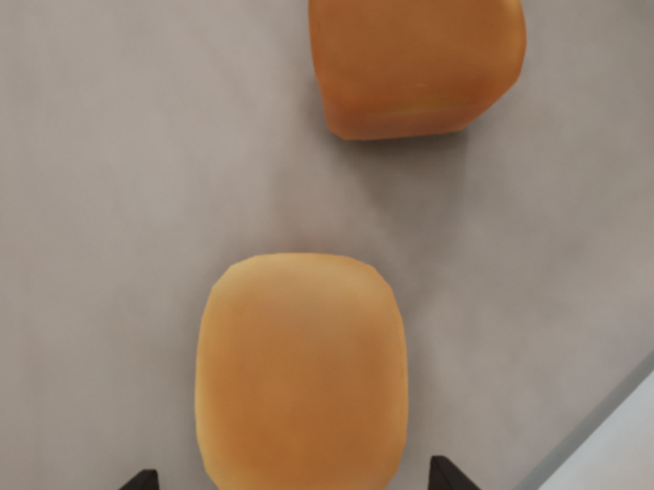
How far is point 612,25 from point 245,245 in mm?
148

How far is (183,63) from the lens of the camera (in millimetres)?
167

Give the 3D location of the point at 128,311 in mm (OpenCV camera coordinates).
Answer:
(-62, 21, 155)

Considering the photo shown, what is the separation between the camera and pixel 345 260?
115mm

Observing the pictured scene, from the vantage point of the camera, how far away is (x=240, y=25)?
6.68 inches

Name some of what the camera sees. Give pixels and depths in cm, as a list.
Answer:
- golden loaf [299, 427]: 10.2 cm

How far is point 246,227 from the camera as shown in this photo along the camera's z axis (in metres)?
0.160

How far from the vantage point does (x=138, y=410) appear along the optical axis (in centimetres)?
15.2

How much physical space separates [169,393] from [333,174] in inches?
3.35

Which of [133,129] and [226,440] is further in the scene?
[133,129]

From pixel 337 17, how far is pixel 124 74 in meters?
0.086

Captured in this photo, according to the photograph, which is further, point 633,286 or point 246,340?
point 633,286

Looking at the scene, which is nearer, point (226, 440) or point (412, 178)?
point (226, 440)

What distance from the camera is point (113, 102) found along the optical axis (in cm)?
16.5

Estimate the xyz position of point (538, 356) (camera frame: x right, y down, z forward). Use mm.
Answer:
(65, 34, 157)

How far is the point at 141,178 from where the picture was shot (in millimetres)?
161

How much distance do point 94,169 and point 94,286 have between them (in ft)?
0.125

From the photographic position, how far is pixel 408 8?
116mm
